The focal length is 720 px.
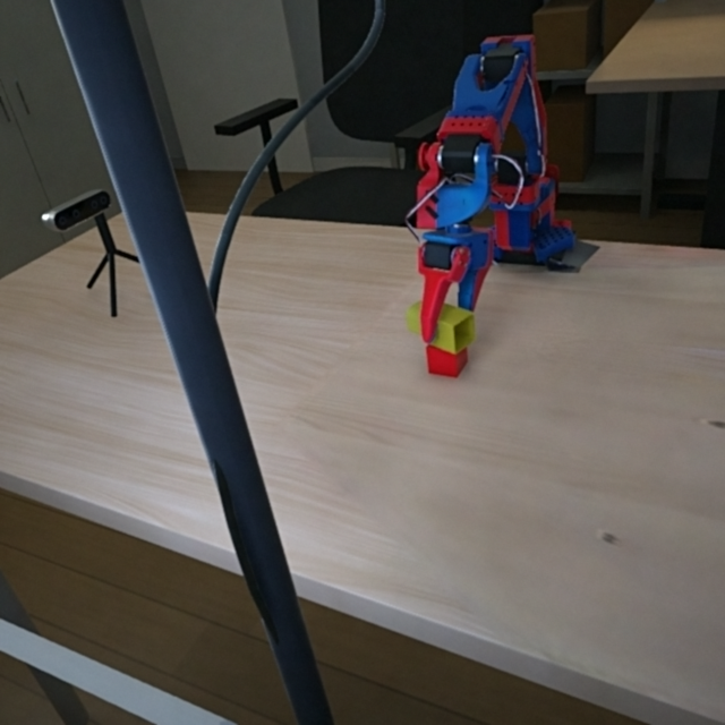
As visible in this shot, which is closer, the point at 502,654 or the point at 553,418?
the point at 502,654

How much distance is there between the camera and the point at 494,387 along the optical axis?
0.669 meters

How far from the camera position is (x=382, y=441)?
2.058 ft

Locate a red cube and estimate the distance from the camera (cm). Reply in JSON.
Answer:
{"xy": [450, 366], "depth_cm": 68.5}

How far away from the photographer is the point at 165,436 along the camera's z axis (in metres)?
0.679

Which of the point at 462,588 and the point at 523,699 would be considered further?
the point at 523,699

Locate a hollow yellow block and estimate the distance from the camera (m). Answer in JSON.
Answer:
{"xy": [450, 327], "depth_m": 0.655}

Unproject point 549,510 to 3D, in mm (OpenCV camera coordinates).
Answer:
(139, 109, 532)

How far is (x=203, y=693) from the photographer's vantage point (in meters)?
1.279

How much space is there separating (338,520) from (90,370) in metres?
0.397

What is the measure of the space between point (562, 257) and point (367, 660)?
2.700 feet

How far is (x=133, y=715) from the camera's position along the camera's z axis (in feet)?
4.147

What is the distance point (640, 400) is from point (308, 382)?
0.311 metres

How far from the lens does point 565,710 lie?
1160 mm

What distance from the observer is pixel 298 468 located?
61.3 cm

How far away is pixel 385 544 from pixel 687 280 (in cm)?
47.8

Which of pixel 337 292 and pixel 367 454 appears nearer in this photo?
pixel 367 454

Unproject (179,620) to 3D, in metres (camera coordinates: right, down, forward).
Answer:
(-0.362, 0.510, 1.424)

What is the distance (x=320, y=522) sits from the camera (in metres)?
0.555
